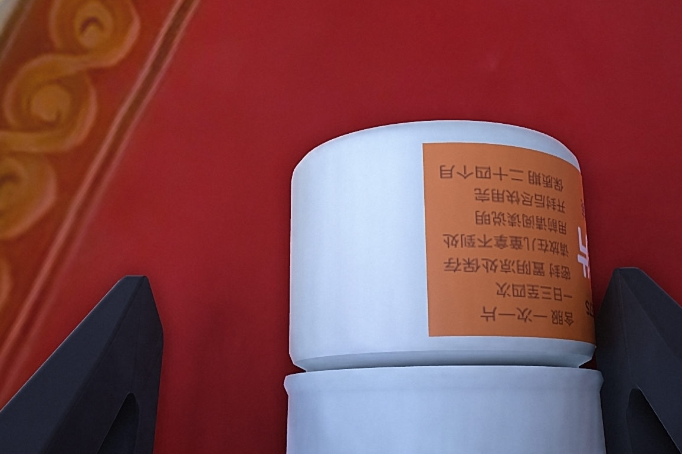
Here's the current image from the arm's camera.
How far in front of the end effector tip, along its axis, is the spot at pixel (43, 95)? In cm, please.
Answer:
4.7 cm
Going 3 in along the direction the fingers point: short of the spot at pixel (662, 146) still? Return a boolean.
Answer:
False
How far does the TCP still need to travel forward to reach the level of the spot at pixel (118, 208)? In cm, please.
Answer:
2.9 cm
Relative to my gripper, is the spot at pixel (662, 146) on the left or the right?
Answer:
Right
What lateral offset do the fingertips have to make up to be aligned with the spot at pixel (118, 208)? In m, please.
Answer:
Left by 0.043 m
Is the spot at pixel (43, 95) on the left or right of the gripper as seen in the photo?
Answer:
Left
